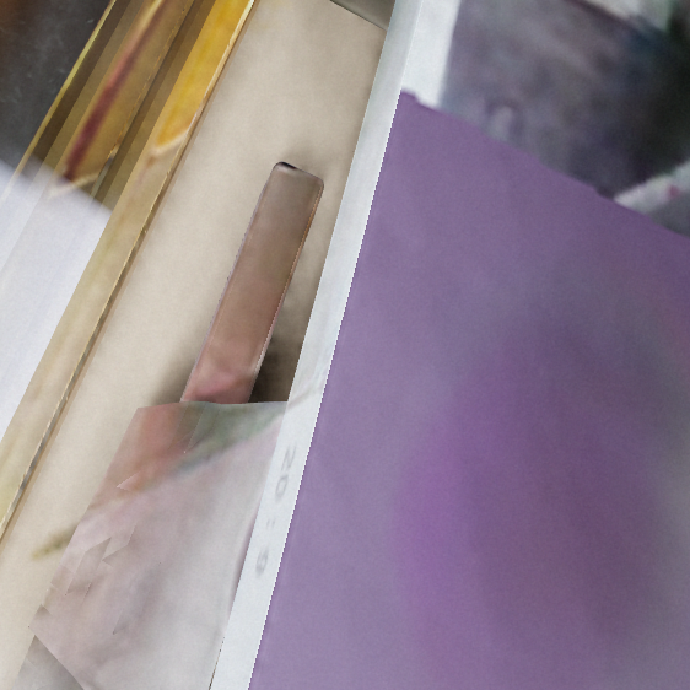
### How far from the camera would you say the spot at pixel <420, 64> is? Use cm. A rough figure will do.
7

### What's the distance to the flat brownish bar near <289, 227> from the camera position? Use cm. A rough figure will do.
11

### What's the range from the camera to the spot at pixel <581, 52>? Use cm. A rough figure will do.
8

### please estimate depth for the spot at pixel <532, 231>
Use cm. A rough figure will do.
7

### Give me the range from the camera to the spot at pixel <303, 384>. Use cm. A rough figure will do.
7

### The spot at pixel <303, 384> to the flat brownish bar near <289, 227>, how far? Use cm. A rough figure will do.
5

